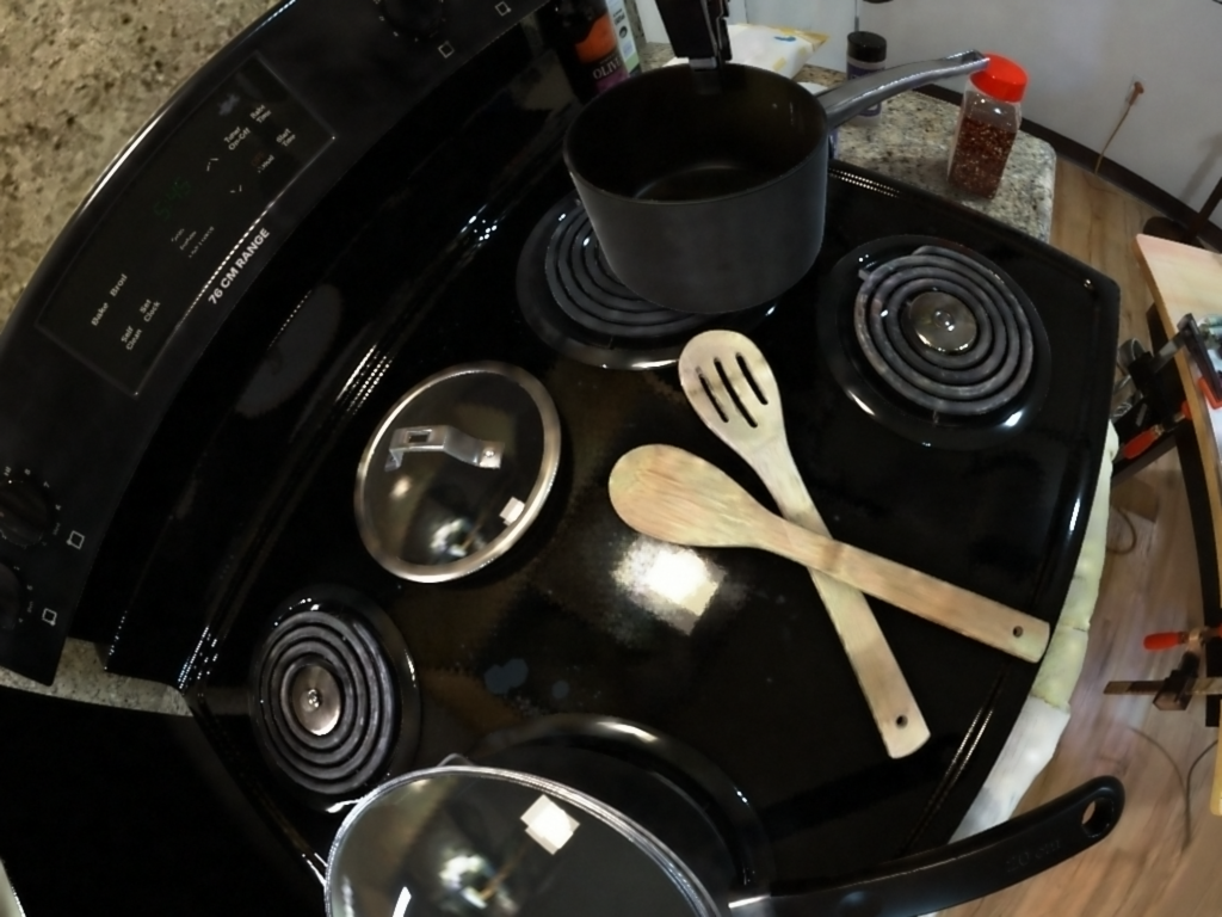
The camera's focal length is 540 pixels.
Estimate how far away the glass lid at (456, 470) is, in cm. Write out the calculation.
True size ≈ 17.5 cm
Edges: (372, 556), (542, 385)
Size in the image = √((542 - 372)² + (556 - 385)²) = 241 px
Distance = focal length × true size / size in the image = 540 × 17.5 / 241 = 39.2 cm
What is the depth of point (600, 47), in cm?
46.8
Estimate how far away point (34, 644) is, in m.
0.228
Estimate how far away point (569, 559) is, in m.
0.345
